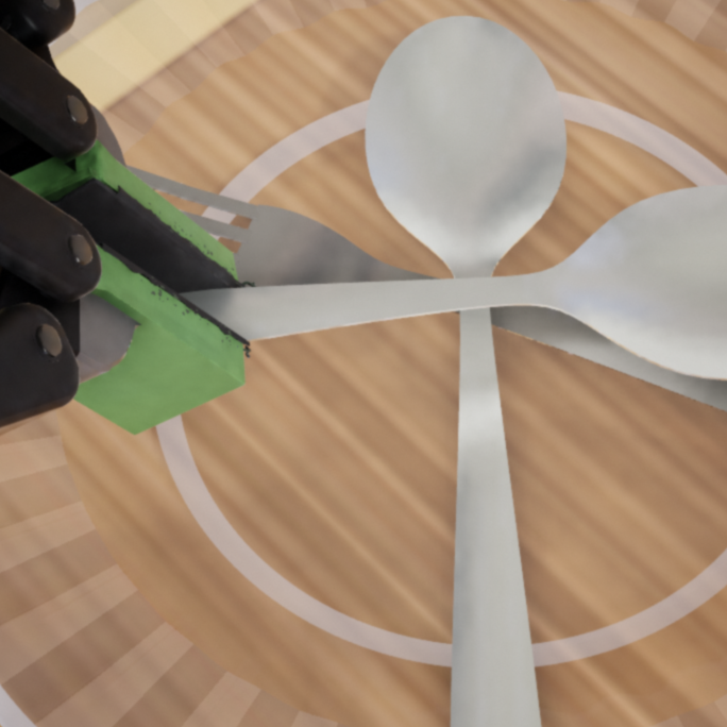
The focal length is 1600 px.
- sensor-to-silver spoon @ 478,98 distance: 32.0 centimetres
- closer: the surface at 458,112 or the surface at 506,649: the surface at 506,649
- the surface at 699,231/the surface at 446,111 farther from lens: the surface at 446,111
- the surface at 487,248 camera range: 30.0 centimetres
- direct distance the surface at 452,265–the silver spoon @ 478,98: 4.2 centimetres
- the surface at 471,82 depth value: 32.1 centimetres
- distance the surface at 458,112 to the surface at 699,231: 6.5 centimetres
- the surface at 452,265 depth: 29.7 centimetres
